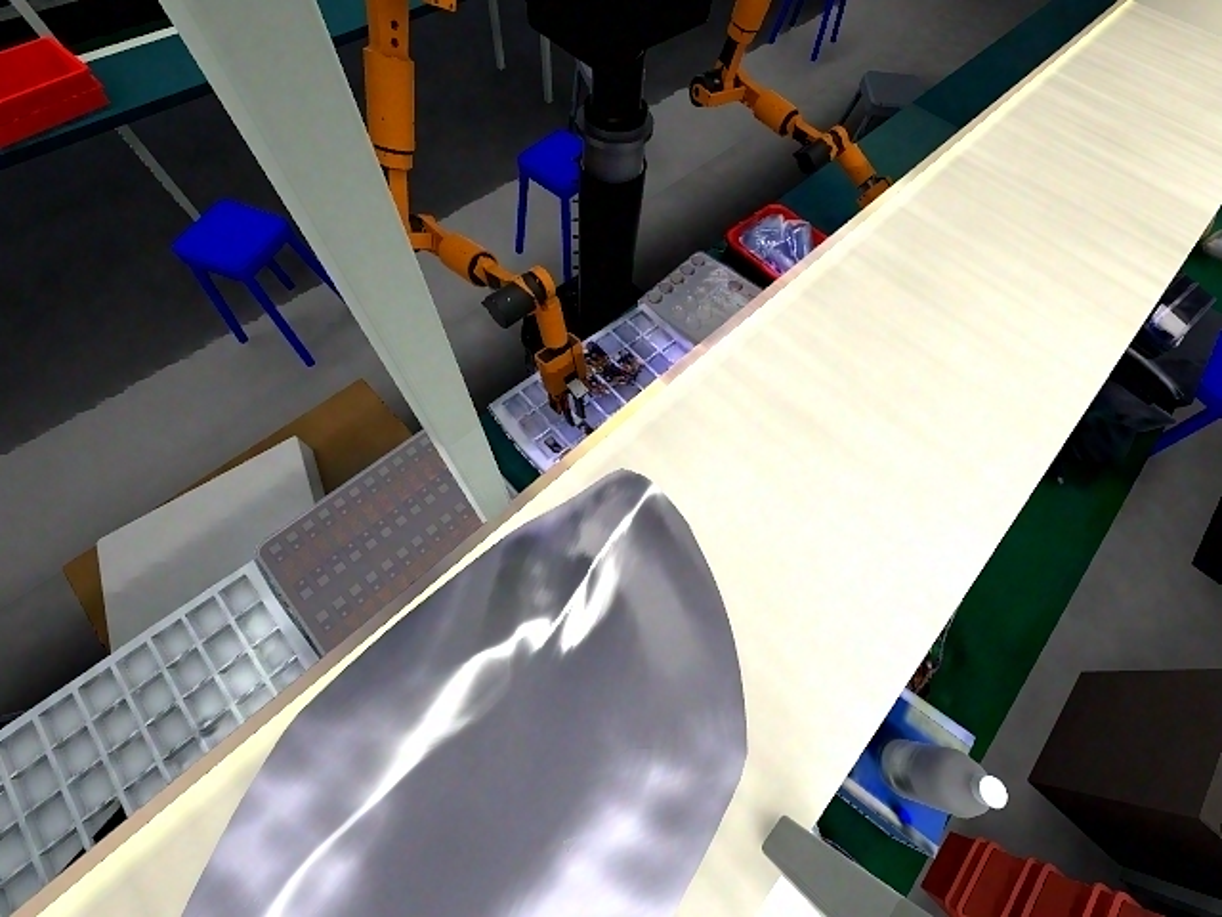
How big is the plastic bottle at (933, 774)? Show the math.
Real span ≈ 16.5 cm
Edge pixels: (880, 755), (1006, 800)
Apparent span = √((1006 - 880)² + (800 - 755)²) = 134 px
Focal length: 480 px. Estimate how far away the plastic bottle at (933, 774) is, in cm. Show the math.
Distance from the camera = focal length · real span / apparent span = 480 · 16.5 / 134 = 59.1 cm
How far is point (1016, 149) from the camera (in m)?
0.873
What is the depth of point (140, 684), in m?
0.745
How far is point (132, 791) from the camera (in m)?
0.698
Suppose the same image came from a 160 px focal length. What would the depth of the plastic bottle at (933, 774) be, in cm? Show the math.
Distance from the camera = focal length · real span / apparent span = 160 · 16.5 / 134 = 19.7 cm
